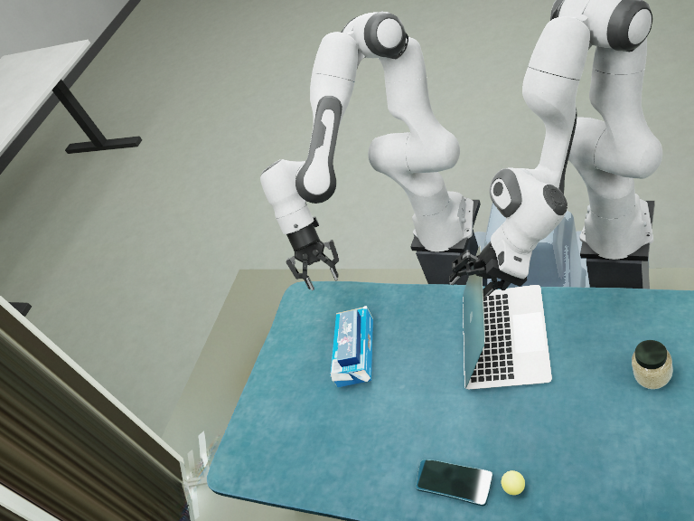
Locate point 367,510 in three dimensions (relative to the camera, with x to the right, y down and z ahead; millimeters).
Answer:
(48, 589, 1628)

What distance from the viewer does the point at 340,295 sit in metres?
2.108

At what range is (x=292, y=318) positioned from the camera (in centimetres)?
211.2

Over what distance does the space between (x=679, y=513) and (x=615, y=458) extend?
16.2cm

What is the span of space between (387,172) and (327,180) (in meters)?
0.281

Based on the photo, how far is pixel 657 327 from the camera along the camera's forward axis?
1.680 meters

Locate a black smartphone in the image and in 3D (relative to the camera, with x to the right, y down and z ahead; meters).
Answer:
[442,476], at (0.222, 0.502, 1.610)

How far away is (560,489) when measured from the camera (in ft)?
4.947

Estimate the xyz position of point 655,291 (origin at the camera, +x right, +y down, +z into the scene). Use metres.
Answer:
(0.781, 0.079, 1.747)

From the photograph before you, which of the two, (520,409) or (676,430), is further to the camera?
(520,409)

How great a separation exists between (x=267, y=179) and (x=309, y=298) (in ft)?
1.702

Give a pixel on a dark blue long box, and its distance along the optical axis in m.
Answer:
[348,349], 1.840 m

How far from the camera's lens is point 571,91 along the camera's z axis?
55.77 inches

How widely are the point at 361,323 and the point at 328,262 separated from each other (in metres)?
0.220

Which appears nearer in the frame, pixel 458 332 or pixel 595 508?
pixel 595 508

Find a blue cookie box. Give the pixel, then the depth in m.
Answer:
(339, 375), 1.834 m

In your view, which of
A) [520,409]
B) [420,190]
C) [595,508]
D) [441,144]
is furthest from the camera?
[420,190]

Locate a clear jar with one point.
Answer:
[658, 378]

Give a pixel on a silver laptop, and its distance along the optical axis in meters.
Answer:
(494,325), 1.834 meters

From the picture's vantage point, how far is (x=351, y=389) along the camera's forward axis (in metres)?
1.868

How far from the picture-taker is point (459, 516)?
1.544 m

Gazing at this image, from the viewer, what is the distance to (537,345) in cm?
175.4
